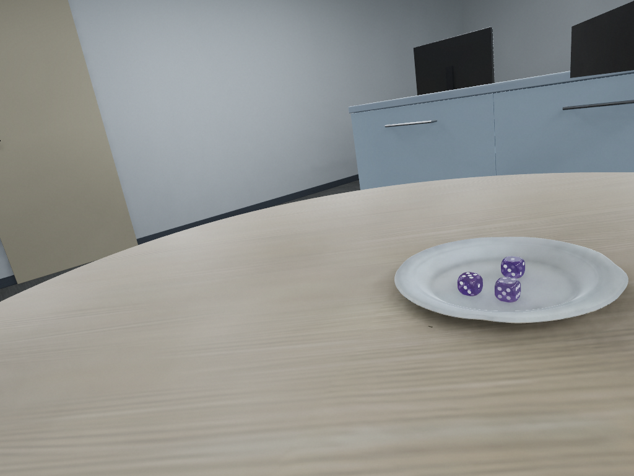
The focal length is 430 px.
I'm trying to figure out how much farther back the purple die @ column 471, row 280 is than the point at column 232, row 385. Any idea?
[A] 5 cm
[B] 10 cm
A
I'm trying to figure out how much farther back the point at column 536, row 80 is than the point at column 451, row 300. Any idea?
[A] 81 cm
[B] 312 cm
[C] 159 cm
[D] 613 cm
A
I'm trying to figure out how much farther back the point at column 108, row 330 is than the white plate @ column 594, row 281. Any idea?
[A] 4 cm
[B] 2 cm
[C] 7 cm
[D] 15 cm
C
I'm trying to figure out how much farther back the point at column 270, row 273 is than the point at column 143, row 467. Any idea?
[A] 9 cm
[B] 23 cm
[C] 15 cm
B
